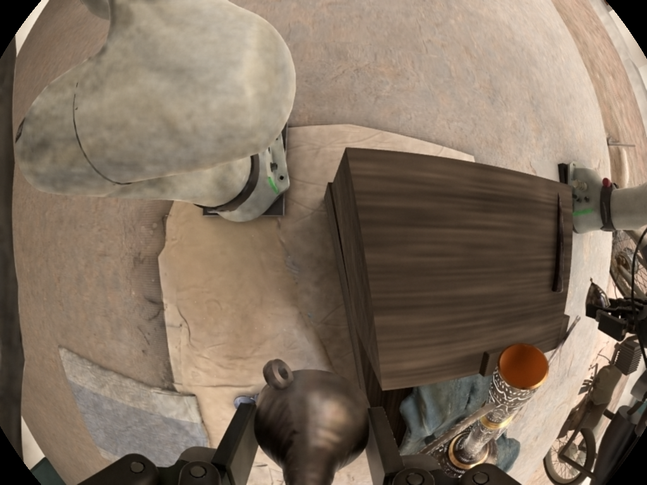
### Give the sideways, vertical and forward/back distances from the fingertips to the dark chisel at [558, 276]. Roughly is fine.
0.25 m right, 0.04 m up, 0.09 m forward.

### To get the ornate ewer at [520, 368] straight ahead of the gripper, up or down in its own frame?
Down.

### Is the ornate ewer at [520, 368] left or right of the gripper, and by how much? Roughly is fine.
0.18 m right.

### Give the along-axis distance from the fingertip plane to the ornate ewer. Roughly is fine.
0.07 m.

